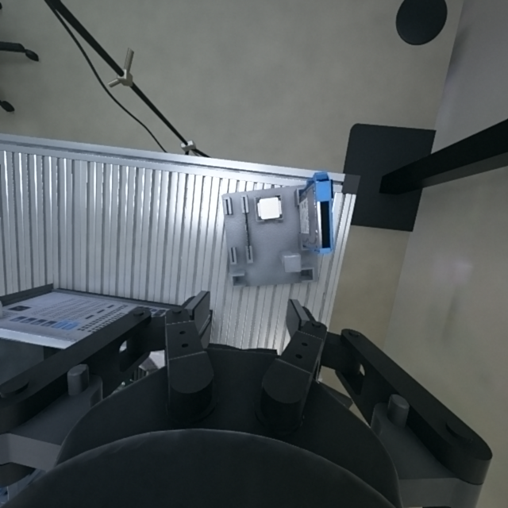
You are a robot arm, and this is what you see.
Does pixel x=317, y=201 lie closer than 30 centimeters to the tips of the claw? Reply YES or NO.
YES
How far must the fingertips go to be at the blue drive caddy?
21.0 centimeters
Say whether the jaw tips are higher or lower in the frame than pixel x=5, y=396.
higher
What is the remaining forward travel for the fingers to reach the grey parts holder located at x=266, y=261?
28.7 centimeters
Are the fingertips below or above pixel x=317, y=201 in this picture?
below
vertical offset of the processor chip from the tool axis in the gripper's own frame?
10.5 centimeters up
